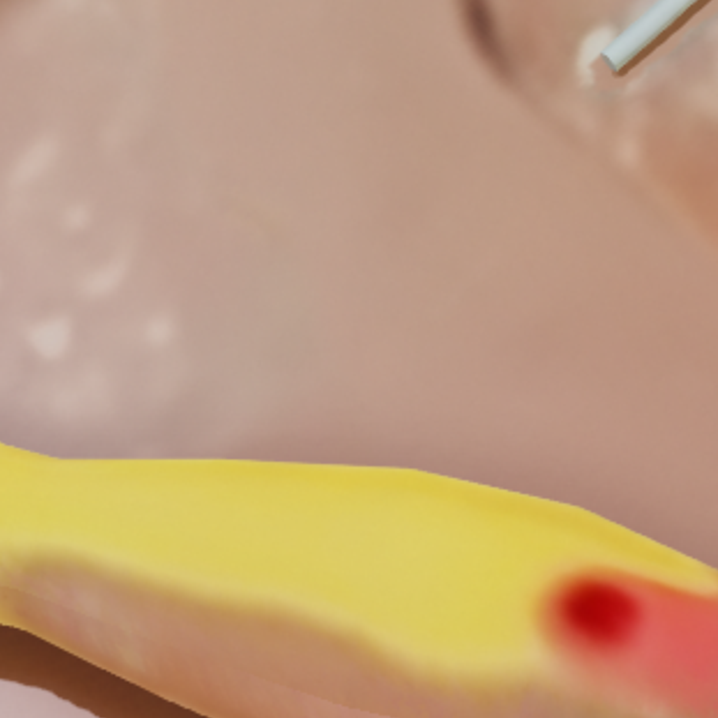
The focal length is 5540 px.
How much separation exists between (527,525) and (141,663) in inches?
1.43

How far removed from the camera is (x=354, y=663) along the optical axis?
48.1 cm

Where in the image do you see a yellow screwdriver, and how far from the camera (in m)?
(552,666), 0.479 m

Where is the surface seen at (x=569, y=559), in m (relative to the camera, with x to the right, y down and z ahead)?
(0.018, 0.018, 0.483)

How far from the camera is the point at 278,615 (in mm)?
483

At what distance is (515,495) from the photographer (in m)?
0.491

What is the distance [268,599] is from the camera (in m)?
0.483

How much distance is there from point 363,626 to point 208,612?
14 mm

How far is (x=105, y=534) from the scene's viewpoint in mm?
488

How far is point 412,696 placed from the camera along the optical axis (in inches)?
18.93

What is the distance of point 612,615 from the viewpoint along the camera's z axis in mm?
481

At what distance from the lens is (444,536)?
48.3cm

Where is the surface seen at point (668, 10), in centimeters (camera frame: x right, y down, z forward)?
(2.9, -3.3, 52.7)
